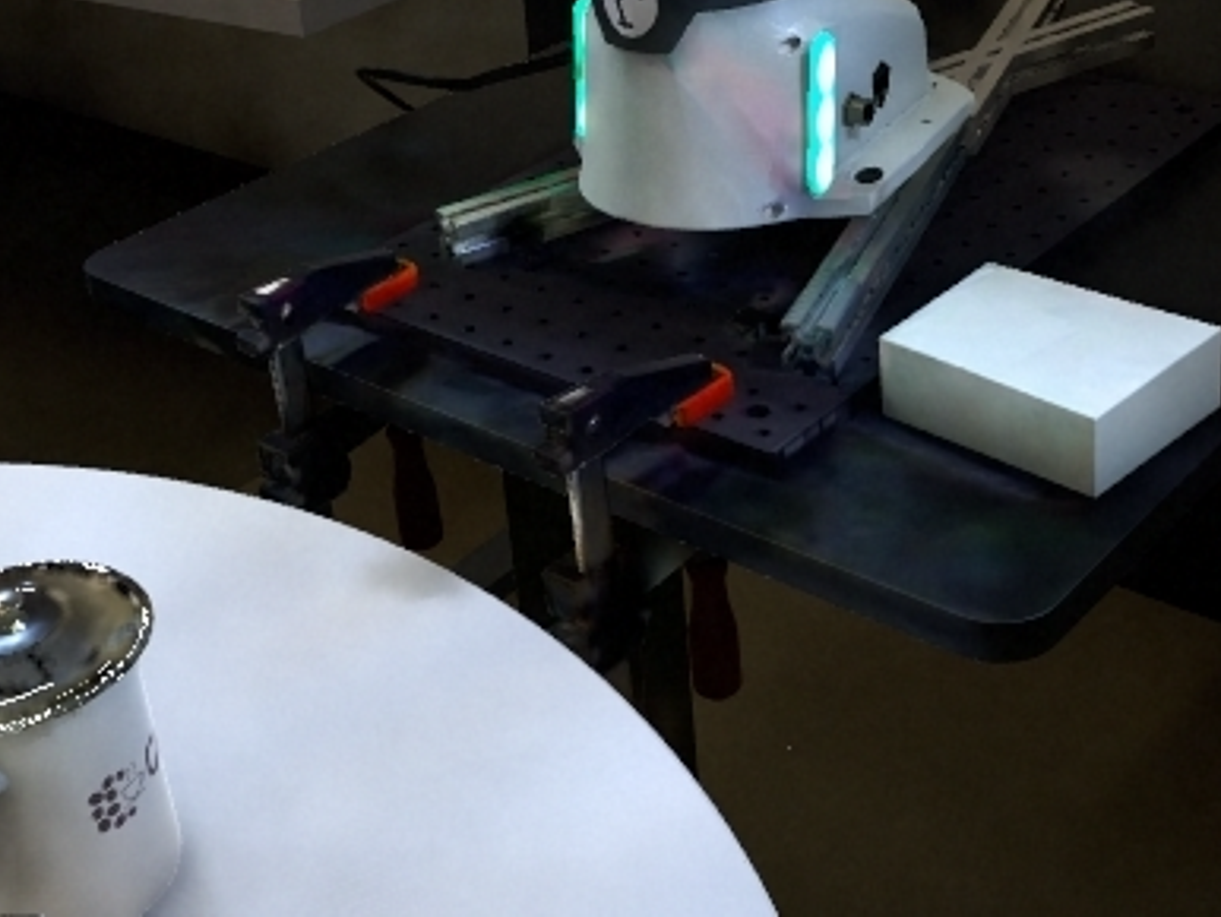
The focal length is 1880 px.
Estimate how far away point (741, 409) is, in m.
0.820
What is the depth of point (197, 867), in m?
0.674
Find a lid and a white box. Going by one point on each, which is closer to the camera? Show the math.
Lid: at (68, 611), depth ≈ 63.5 cm
White box: at (1070, 412), depth ≈ 74.4 cm
Comparison: 63.5 < 74.4
Closer: lid
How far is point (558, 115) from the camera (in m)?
1.196
